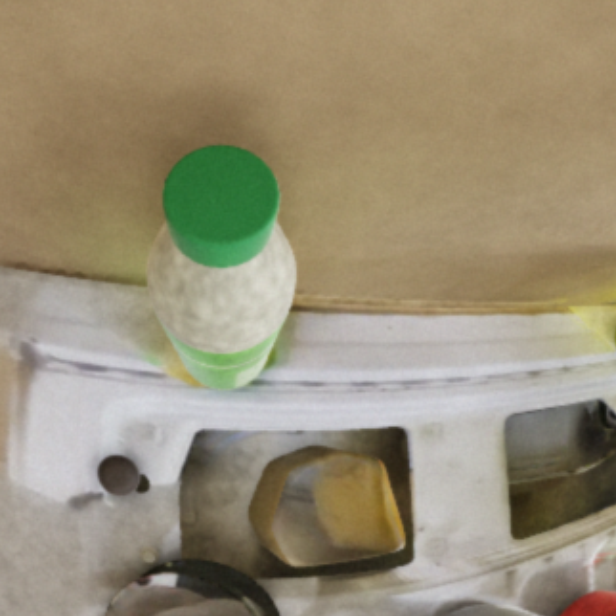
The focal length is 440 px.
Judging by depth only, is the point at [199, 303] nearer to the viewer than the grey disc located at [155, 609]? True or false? true
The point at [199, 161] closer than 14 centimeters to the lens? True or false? true
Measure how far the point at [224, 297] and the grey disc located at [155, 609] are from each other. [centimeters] 23.5 centimeters
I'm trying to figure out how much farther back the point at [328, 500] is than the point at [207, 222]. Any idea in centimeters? 20.1 centimeters
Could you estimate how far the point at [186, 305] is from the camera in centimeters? 13.1 centimeters
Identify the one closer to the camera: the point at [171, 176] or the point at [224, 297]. the point at [171, 176]
